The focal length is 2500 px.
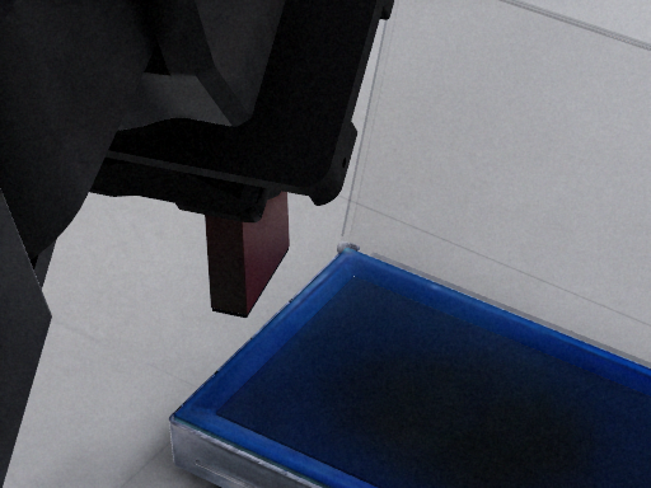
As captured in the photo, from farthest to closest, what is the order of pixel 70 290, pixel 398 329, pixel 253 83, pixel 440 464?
pixel 70 290, pixel 398 329, pixel 440 464, pixel 253 83

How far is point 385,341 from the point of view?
0.68 m

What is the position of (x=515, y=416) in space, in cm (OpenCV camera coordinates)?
(5.0, 4.5, 65.2)

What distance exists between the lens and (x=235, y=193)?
0.56m

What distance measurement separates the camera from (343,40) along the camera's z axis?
0.55 metres

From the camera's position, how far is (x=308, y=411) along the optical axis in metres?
0.66

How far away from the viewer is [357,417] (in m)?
0.65

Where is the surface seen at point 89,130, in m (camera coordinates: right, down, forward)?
(-0.044, -0.021, 0.465)

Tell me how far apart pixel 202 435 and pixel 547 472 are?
9.0cm

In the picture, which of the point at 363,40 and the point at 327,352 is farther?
the point at 327,352

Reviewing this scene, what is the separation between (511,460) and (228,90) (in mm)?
172

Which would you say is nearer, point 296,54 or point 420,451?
point 296,54

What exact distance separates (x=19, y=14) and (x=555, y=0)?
42.8cm

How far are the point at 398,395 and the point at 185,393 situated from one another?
0.07 m

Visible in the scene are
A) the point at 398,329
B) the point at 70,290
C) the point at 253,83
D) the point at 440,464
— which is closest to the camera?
the point at 253,83

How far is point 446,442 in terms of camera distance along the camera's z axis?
0.65 meters

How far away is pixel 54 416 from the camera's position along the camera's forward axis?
2.247 feet

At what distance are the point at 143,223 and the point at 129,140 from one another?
7.89 inches

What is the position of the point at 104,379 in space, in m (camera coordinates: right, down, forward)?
(-0.061, 0.038, 0.696)

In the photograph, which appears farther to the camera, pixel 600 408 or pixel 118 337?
pixel 118 337

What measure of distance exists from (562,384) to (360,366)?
5.4cm

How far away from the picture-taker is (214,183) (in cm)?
56.0

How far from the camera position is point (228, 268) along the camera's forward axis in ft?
2.11
